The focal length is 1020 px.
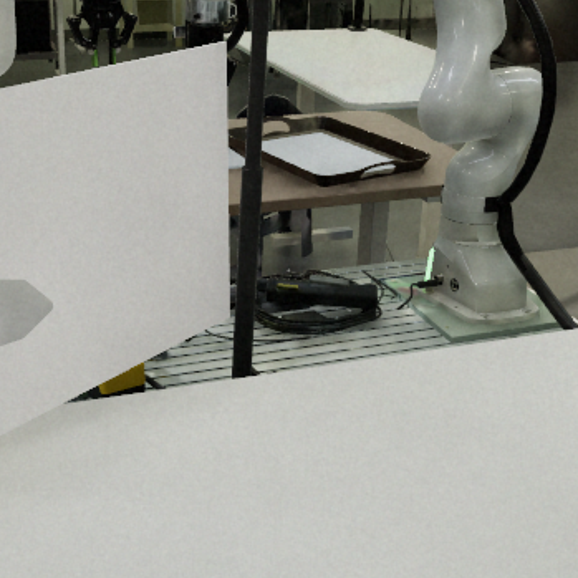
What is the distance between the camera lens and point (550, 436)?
4.143ft

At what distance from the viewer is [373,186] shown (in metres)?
1.987

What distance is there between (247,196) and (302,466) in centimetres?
41.9

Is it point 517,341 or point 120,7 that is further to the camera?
point 120,7

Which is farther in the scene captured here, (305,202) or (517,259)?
(305,202)

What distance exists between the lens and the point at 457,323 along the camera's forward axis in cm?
173.7

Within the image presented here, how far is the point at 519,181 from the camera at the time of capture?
66.56 inches

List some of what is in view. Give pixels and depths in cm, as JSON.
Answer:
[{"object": "handheld enabling switch", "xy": [323, 297], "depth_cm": 176.0}, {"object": "brown tray", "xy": [408, 163], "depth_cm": 204.3}]

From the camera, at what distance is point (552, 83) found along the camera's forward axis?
1611mm

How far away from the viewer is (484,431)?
1267 mm

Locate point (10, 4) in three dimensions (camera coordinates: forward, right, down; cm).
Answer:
(140.3, -38.5, -39.4)

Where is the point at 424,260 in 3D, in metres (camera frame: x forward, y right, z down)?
(2.032, 0.265, -0.055)

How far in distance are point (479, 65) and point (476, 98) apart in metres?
0.055

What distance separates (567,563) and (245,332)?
0.617 meters

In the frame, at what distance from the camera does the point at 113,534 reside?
1.044 meters

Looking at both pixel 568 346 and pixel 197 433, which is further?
pixel 568 346

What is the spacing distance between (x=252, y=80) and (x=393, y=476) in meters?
0.552

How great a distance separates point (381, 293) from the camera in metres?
1.828
